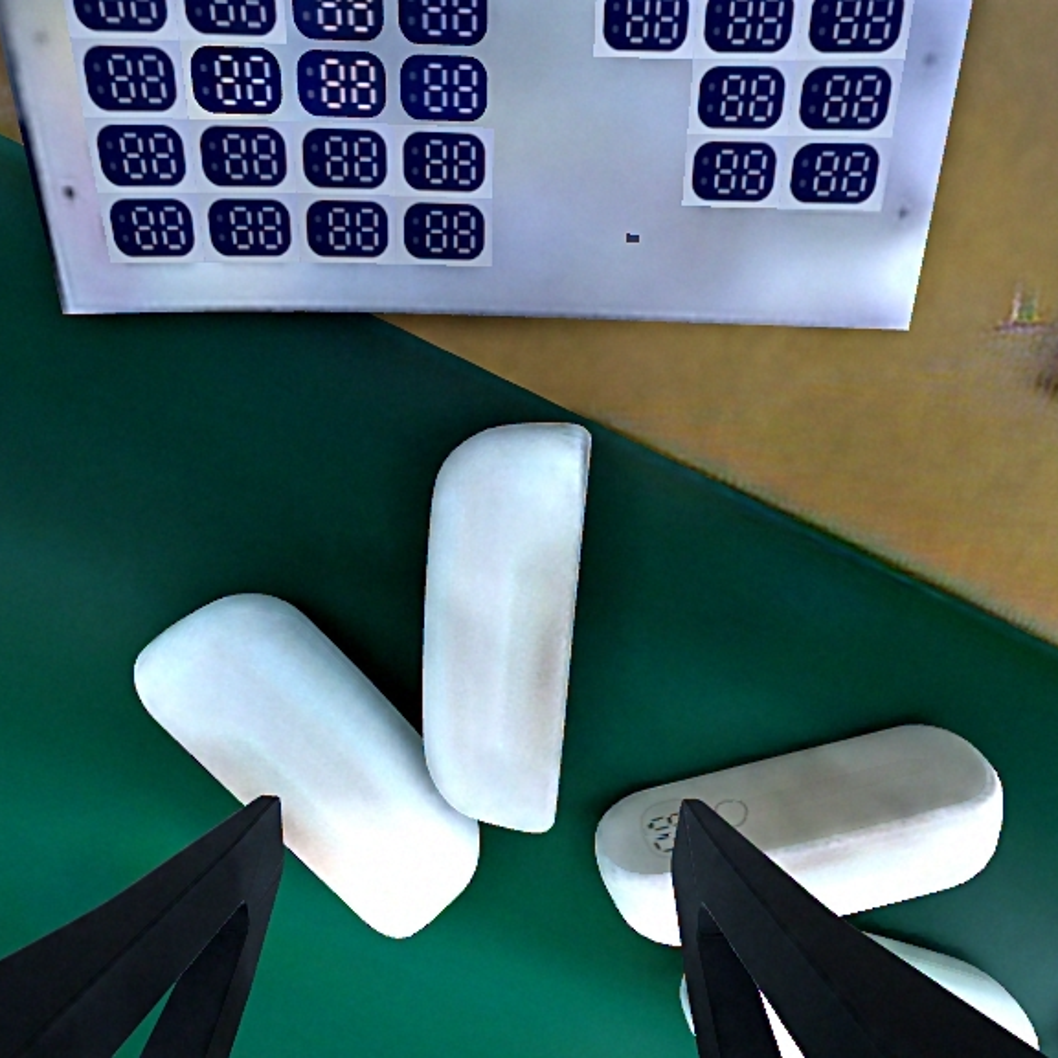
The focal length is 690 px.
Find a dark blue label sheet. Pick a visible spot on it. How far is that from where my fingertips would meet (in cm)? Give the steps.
Where the fingertips would meet: pixel (479, 829), depth ~ 10.9 cm
Dark blue label sheet: pixel (693, 179), depth ~ 16.2 cm
Forward = object depth - fingertip depth = 16.2 - 10.9 = 5.3 cm
Right of the fingertips ~ 4.7 cm
Down from the fingertips ~ -12.9 cm
Distance = sqrt(forward**2 + right**2 + down**2) = sqrt(5.3**2 + 4.7**2 + (-12.9)**2) = 14.7 cm
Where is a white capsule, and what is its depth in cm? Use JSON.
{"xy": [495, 574], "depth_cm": 15.8}
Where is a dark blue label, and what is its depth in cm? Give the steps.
Location: (463, 98)
Edges: (400, 88), (486, 88)
Apparent span = 486 - 400 = 86 px
True span ~ 1.9 cm
Distance = focal length * true span / apparent span = 690 * 1.9 / 86 = 15.2 cm
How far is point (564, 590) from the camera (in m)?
0.157
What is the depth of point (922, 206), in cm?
16.1
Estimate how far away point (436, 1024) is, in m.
0.240
